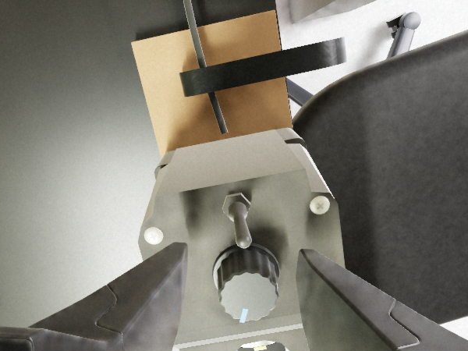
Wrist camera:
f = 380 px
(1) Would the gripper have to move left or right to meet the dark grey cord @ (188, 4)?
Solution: left
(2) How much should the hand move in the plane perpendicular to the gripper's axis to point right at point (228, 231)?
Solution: left by 0.004 m, up by 0.006 m
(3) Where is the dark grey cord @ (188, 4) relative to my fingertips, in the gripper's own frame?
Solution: left by 0.025 m, up by 0.082 m, forward by 0.103 m
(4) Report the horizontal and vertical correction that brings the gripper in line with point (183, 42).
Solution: left by 0.028 m, up by 0.065 m
